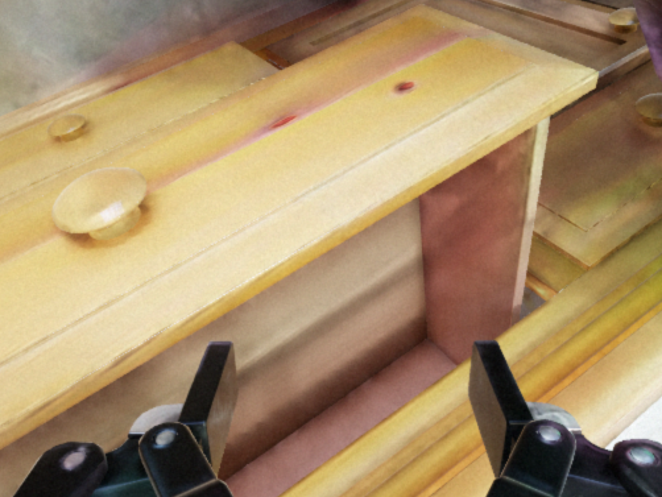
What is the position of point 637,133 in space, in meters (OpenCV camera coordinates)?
(0.306, -0.114, 0.526)

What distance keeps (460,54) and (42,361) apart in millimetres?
277

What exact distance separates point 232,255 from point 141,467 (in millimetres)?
133

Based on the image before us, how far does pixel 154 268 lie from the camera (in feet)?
0.79

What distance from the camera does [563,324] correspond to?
0.40 m

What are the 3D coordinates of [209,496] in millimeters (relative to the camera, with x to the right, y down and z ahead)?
(-23, 47, 99)

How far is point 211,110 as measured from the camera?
338 mm

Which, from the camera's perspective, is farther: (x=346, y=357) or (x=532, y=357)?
(x=346, y=357)

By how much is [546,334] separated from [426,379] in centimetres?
24.0

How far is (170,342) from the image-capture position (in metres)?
0.23

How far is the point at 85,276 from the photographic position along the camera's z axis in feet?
0.80

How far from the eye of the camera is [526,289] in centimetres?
48.1

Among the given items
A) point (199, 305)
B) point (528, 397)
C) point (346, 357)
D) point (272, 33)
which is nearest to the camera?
point (199, 305)

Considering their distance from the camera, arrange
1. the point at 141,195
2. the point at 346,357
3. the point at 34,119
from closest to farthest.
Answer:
the point at 141,195 < the point at 346,357 < the point at 34,119

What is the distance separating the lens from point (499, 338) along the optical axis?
0.40 metres

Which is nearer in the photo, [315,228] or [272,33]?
[315,228]

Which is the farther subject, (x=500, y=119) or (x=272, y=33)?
(x=272, y=33)

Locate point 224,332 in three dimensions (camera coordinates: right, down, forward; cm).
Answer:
(-8.9, 7.1, 44.4)

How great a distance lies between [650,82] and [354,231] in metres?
0.51

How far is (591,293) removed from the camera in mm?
414

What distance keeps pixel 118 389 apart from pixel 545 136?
1.174ft

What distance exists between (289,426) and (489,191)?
1.143ft

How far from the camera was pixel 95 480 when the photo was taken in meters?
0.11
